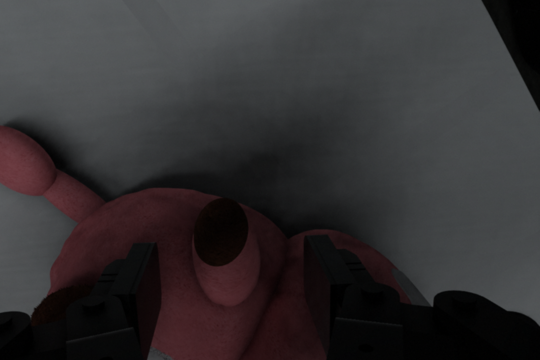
> Right or left: which way to slide the gripper toward pixel (311, 330)?
right
> Do you need to move left to be aligned with pixel (365, 36)?
no
> Would the gripper still be short of pixel (365, 36) after advancing 20 cm in the direction it points?
no
> How much more must the gripper move forward for its fingers to be level with pixel (311, 330) (centimetres)?
1.6 cm
